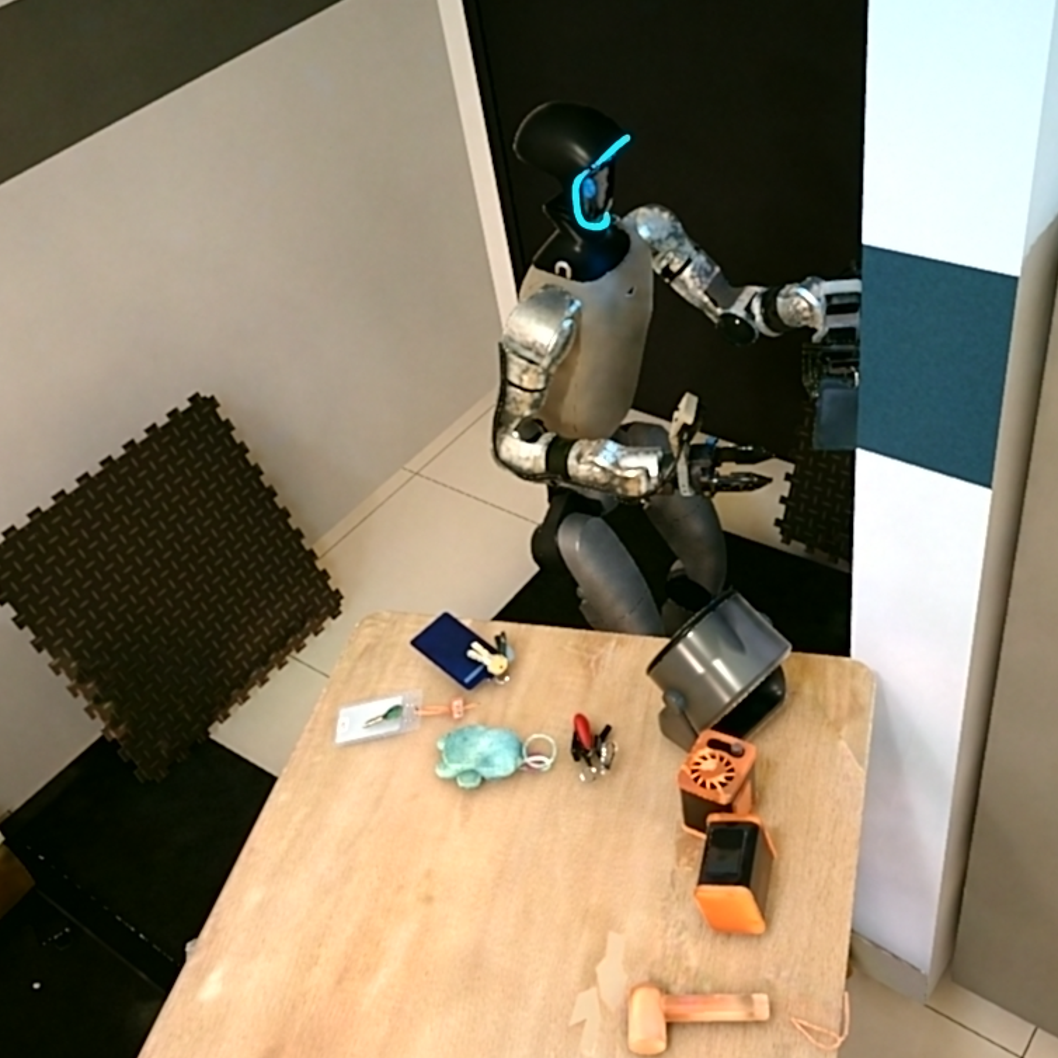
### wondering how long the orange black box at (748, 859) is
Best guess, 0.12 m.

### Depth reading at the teal plush keychain at (494, 761)?
That's 1.48 m.

### How far is the orange black box at (748, 859) from me, looking through this camera?
It's about 1.28 m away.

### Estimate how far from the lens the dark blue card holder at (449, 637) is.
Roughly 1.62 m from the viewpoint.

